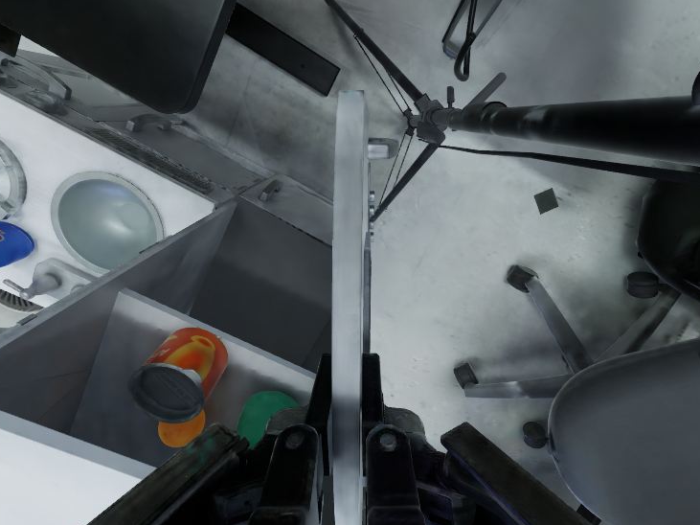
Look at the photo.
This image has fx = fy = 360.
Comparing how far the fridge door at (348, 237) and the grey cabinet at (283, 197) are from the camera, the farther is the grey cabinet.
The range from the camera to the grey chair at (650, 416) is 590 millimeters.
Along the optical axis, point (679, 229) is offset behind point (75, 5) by 560 millimeters.
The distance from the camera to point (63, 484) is 207 millimeters.
